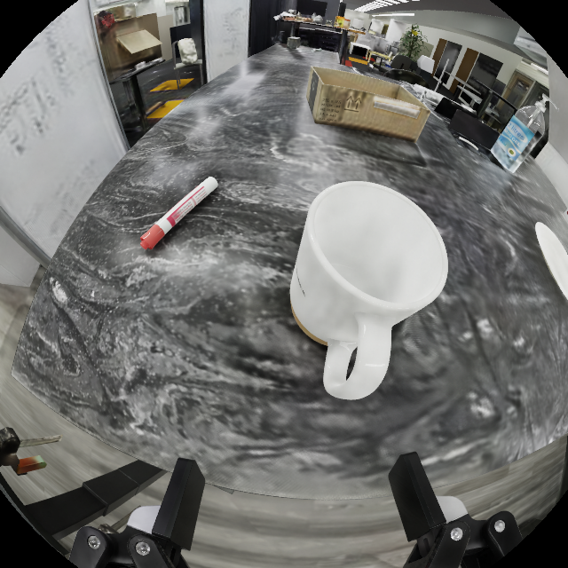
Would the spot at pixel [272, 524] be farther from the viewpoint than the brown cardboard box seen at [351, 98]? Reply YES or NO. YES
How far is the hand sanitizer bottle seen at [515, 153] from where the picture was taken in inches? 16.3
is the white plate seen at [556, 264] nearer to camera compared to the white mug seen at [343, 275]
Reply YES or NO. NO
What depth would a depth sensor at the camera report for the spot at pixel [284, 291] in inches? 9.0
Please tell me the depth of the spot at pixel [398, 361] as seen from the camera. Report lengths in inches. 8.1
